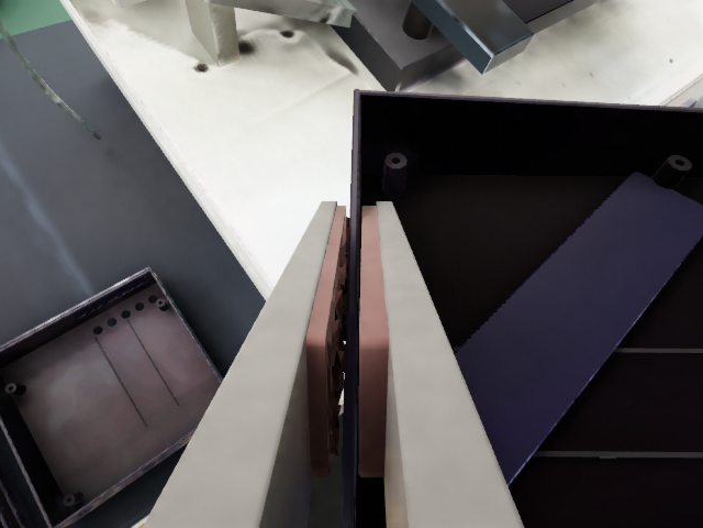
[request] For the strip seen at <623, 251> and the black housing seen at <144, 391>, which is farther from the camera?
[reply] The black housing, by depth.
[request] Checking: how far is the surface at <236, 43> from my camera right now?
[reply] Approximately 22.6 centimetres.
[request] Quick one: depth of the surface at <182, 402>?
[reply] Somewhere near 28.2 centimetres.
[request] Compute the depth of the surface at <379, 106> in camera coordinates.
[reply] It's about 10.6 centimetres away.
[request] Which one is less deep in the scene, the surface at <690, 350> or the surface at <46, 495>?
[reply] The closer one is the surface at <690, 350>.
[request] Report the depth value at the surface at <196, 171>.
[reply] It's roughly 20.8 centimetres from the lens.
